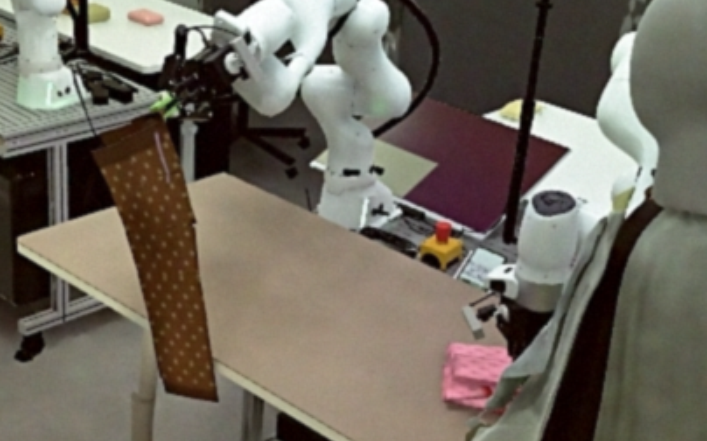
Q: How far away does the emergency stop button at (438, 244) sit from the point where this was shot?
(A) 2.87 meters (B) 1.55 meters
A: (A)
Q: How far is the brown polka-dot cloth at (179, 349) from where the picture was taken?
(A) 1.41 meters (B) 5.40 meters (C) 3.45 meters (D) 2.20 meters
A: (D)
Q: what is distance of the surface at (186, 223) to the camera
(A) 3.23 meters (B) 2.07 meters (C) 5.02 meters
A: (B)
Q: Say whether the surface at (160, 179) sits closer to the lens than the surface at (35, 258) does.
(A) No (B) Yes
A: (B)
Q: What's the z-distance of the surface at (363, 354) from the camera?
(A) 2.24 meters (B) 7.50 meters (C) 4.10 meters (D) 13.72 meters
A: (A)
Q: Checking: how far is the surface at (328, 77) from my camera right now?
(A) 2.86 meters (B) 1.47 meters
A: (A)
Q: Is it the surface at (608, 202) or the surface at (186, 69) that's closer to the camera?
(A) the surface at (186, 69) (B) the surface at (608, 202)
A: (A)
